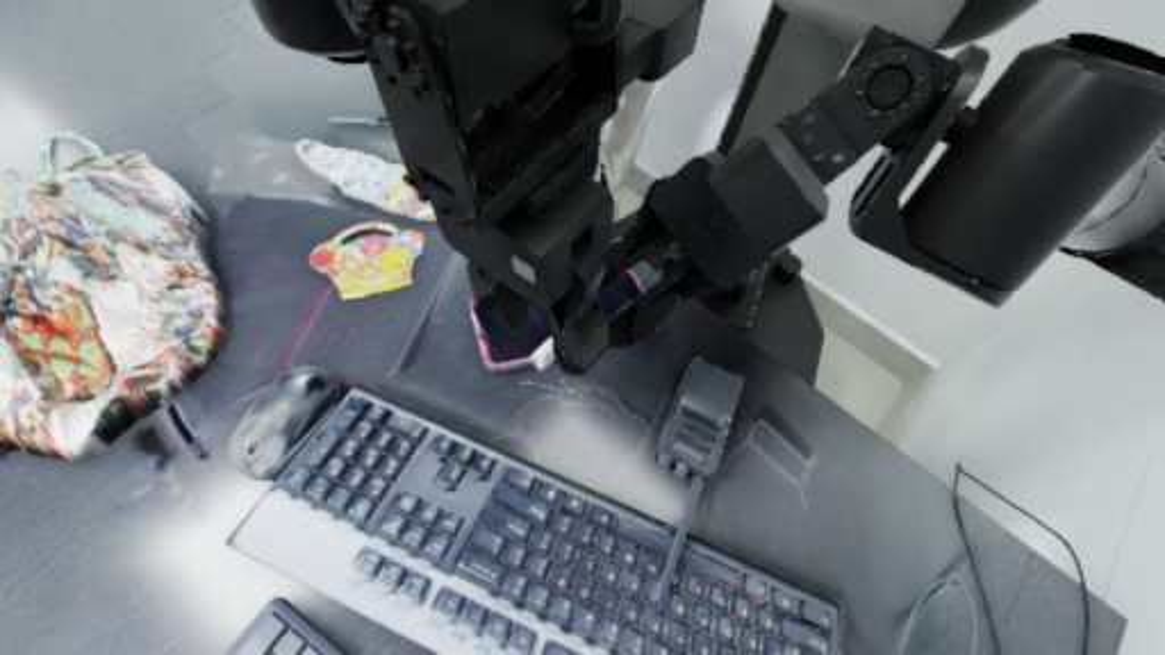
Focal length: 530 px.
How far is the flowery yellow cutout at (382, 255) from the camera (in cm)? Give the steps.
Actual size: about 11.0 cm
Edges: (317, 270), (423, 247)
Size in pixels = sqrt((423 - 317)^2 + (270 - 247)^2) = 108 px
Depth = focal length * actual size / size in pixels = 530 * 11.0 / 108 = 54.0 cm
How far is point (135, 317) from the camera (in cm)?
48.4
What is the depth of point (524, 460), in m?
0.473
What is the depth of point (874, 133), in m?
0.263
